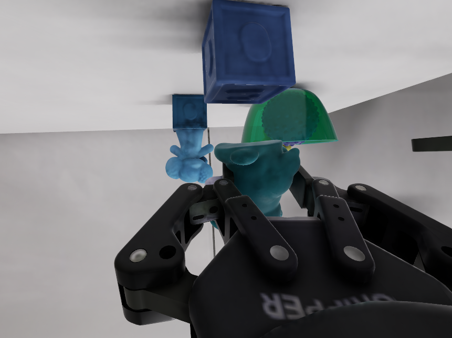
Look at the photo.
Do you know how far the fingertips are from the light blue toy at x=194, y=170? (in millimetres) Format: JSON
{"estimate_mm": 169}
